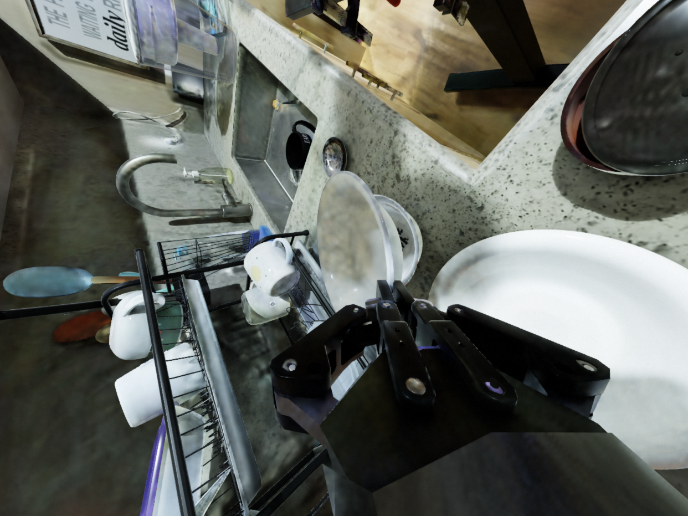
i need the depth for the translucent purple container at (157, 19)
roughly 54.3 centimetres
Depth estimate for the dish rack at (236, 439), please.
roughly 27.7 centimetres
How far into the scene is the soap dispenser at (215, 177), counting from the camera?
roughly 88.7 centimetres
